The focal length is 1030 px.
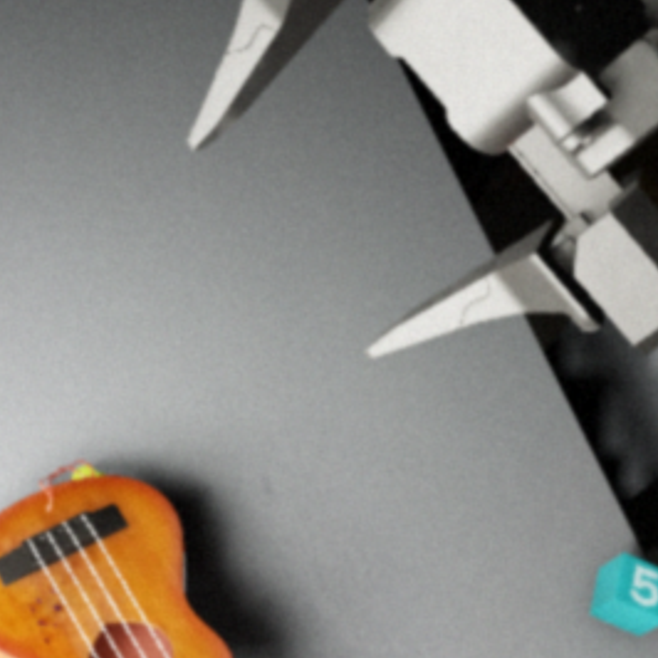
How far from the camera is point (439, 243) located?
0.68 metres

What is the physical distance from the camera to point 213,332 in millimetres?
606

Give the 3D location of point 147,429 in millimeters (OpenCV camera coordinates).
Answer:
(-101, 55, 565)

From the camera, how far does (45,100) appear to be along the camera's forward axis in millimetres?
664

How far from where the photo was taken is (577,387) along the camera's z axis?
0.81m

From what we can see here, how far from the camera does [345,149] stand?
0.70 m

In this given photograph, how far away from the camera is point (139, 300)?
605mm

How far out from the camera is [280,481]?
568 millimetres

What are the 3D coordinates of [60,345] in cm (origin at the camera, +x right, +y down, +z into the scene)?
(-15.2, 0.9, 57.8)

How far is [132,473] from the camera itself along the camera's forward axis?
550mm

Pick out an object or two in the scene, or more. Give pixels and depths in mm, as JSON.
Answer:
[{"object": "teal cube", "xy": [629, 604], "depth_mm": 547}]

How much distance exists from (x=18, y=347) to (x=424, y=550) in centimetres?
25.2
